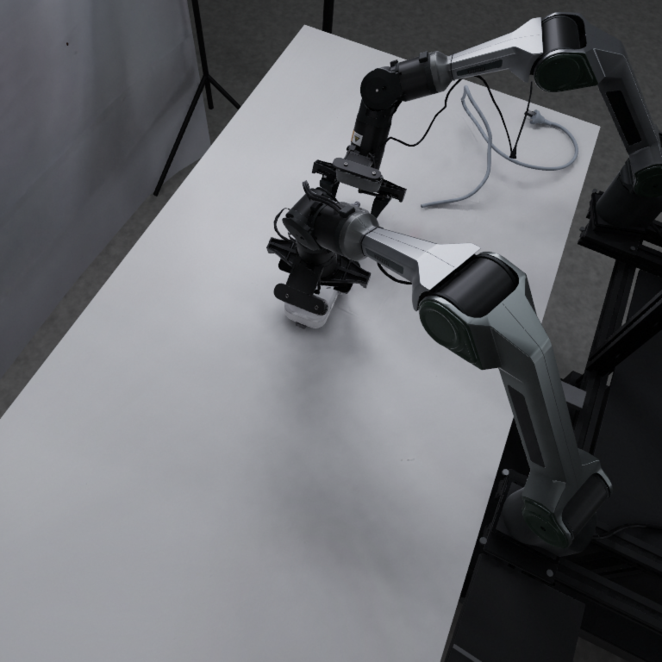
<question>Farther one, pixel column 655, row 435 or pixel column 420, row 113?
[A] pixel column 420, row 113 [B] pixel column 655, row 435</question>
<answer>[A]</answer>
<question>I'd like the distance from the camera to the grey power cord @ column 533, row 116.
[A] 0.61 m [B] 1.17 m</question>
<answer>[B]</answer>
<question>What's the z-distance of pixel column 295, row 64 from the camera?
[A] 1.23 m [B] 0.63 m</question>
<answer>[A]</answer>
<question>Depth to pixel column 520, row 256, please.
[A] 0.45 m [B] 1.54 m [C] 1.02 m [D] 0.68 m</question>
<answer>[C]</answer>
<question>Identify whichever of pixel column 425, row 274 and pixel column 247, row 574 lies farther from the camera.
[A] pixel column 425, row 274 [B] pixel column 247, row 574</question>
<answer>[B]</answer>
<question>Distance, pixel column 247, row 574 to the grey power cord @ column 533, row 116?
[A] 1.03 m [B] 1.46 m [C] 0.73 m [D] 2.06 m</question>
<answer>[A]</answer>
